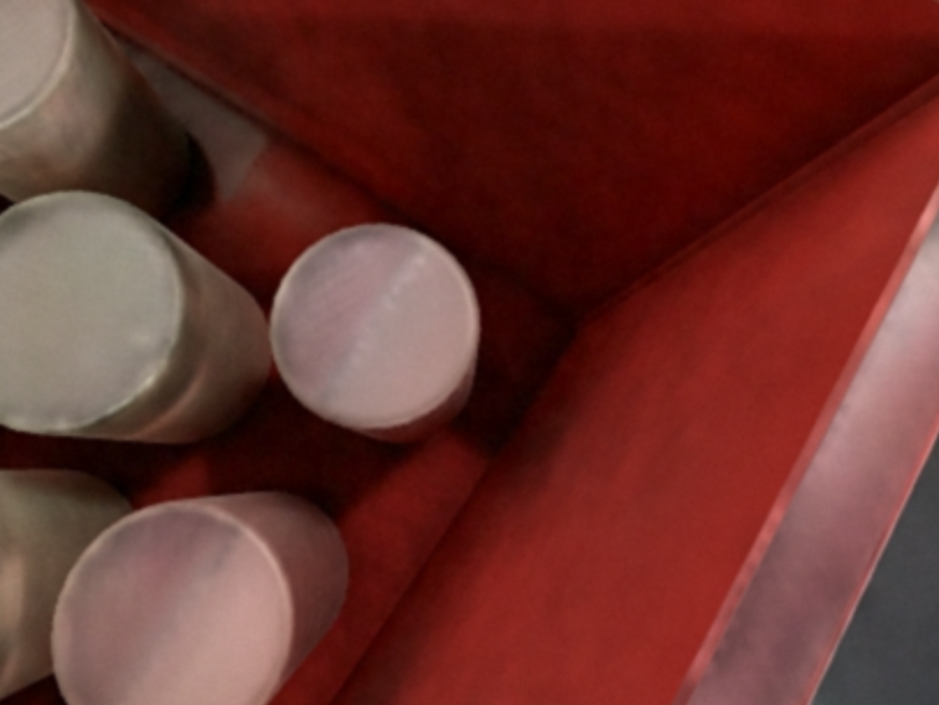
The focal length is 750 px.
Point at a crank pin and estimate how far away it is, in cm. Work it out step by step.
Position in the image: (193, 611)
Edges: (100, 533), (282, 685)
Size in pixels = sqrt((282 - 100)**2 + (685 - 533)**2) = 237 px
True size ~ 4.8 cm
Depth = focal length * true size / size in pixels = 750 * 4.8 / 237 = 15.2 cm
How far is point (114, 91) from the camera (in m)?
0.194
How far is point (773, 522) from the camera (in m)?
0.088
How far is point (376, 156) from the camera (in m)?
0.228
